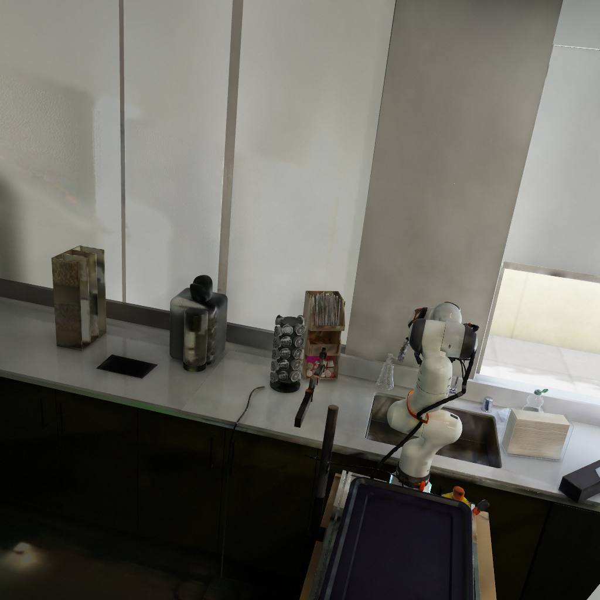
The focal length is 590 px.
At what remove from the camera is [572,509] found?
227.5 cm

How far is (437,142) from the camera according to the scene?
251.8 centimetres

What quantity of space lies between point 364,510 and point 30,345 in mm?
1924

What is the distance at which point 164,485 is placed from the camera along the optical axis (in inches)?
107.60

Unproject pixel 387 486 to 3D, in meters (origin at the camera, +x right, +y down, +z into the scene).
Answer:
(0.297, 0.631, 1.990)

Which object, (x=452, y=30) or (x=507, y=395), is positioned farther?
(x=507, y=395)

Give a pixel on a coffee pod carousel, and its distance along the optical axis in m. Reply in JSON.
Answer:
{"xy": [286, 341], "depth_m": 2.655}

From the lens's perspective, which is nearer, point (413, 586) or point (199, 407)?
point (413, 586)

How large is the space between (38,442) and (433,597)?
6.688 ft

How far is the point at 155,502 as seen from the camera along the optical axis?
278.3 cm

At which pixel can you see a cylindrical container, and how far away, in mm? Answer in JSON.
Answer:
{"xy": [197, 350], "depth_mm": 2807}

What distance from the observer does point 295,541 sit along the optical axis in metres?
2.669

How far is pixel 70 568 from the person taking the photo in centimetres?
275.4

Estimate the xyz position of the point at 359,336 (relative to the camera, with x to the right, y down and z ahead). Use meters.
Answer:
(0.295, 0.181, 2.907)

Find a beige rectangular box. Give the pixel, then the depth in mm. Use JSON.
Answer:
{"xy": [511, 417], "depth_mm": 2460}

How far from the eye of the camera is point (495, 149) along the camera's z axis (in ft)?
8.119

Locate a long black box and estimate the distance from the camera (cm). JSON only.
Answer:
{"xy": [578, 483], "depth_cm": 222.6}

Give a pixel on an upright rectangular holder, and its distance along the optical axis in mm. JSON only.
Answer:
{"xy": [87, 297], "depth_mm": 2900}

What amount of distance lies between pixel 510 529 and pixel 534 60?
1.887m

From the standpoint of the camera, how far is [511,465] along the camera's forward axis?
7.874 feet

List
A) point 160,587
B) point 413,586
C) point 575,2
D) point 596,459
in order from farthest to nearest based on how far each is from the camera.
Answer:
point 160,587 > point 596,459 > point 575,2 > point 413,586

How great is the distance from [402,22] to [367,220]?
0.833 meters
